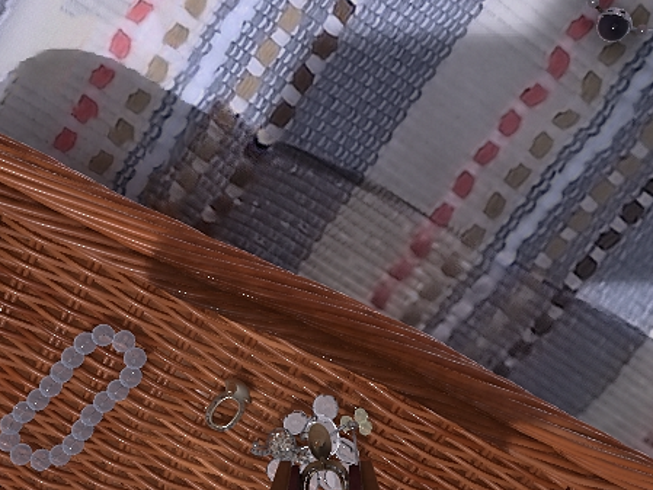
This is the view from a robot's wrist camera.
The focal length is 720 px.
(1) Would the silver chain at column 608, row 21 be farther from the viewpoint than the translucent bead bracelet at column 19, row 457? (yes/no)
Solution: No.
(2) Estimate the extra distance from the camera to the surface at column 218, row 396 compared with the surface at column 434, row 383. [inches]
Solution: 2.3
(3) how far is the small earring at column 231, row 391 from the silver chain at column 608, row 21 in real life
[inches]
Solution: 7.1
